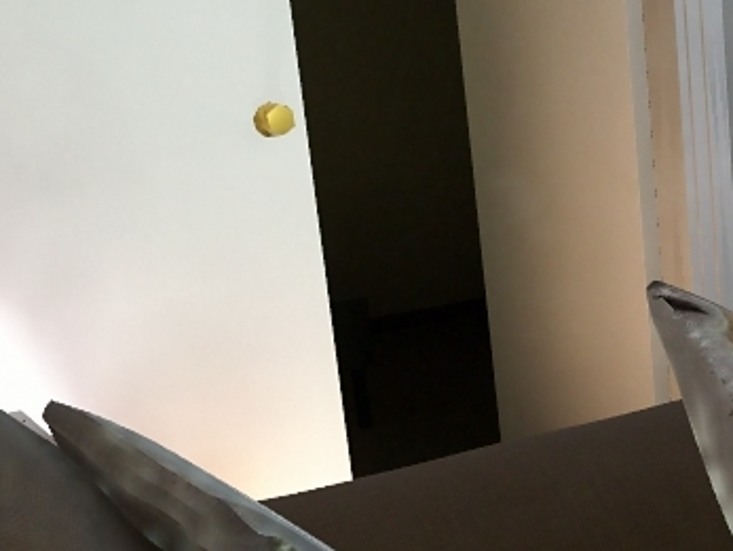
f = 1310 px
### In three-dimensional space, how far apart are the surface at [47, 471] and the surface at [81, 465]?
9.3 centimeters

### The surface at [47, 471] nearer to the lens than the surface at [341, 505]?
yes

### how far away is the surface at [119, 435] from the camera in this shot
70.7 centimeters

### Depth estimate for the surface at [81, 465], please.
75.2 centimeters

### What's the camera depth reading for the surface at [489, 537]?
93.9 centimeters

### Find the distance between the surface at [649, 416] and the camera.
105.4 centimeters

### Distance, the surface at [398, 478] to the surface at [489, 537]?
9.2 centimeters

